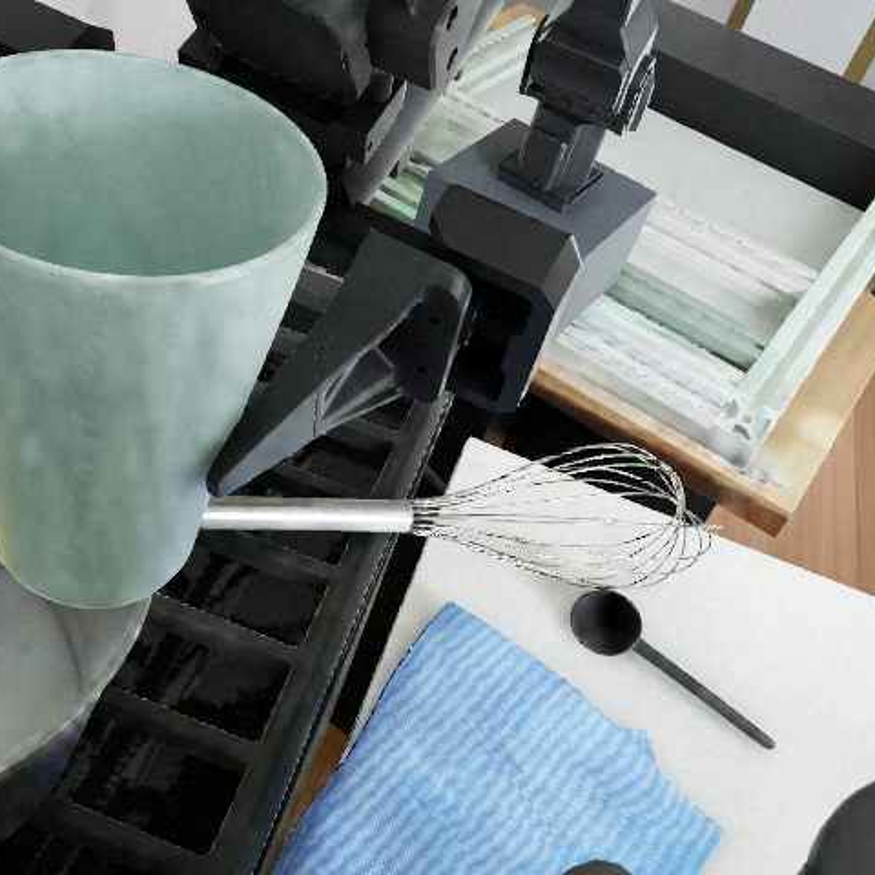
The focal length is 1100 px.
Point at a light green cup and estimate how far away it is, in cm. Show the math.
Position in the image: (172, 179)
Edge pixels: (83, 49), (199, 526)
Span in pixels = sqrt((199 - 83)**2 + (526 - 49)**2) = 491 px
True span ~ 12.2 cm
Distance from the camera = focal length * true span / span in pixels = 1100 * 12.2 / 491 = 27.3 cm
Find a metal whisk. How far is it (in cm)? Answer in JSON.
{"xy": [378, 509], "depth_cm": 51.8}
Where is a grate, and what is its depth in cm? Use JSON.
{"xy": [248, 833], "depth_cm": 41.1}
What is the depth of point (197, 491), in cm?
28.1
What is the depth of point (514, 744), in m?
0.499
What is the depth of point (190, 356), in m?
0.228
